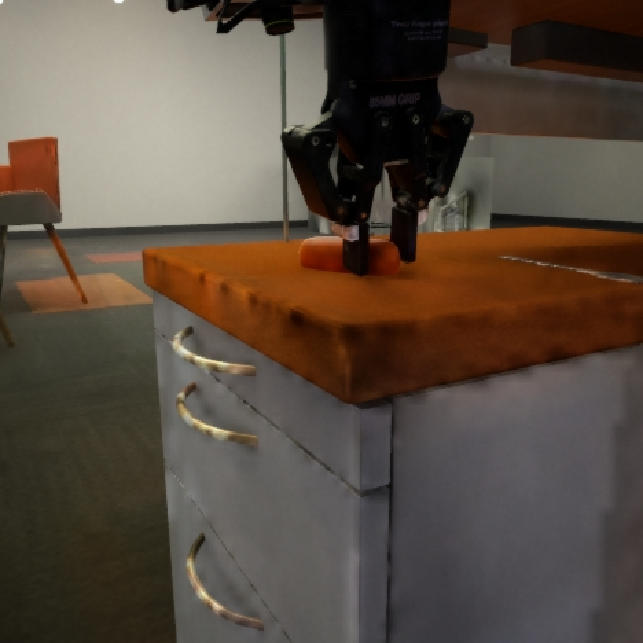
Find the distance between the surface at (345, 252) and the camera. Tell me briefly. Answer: About 420 mm.
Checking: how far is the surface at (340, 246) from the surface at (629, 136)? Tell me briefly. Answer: Approximately 540 mm.
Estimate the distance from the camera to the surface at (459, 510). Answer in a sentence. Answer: The camera is 332 mm from the surface at (459, 510).
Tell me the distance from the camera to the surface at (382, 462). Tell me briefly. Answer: Roughly 297 mm.
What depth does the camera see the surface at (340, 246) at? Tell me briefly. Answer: Around 436 mm.
